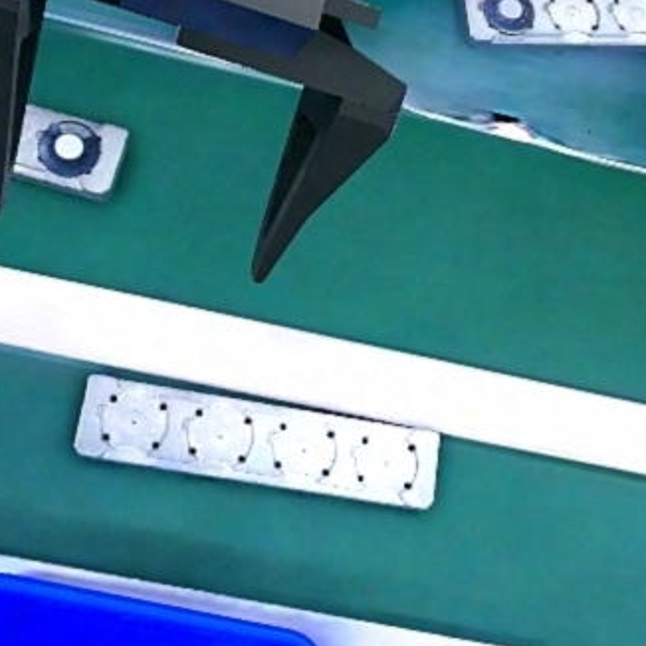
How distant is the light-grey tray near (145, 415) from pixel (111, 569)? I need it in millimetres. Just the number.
88
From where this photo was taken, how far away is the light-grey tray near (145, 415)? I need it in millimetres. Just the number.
524
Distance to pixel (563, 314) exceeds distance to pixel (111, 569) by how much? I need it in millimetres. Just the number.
91
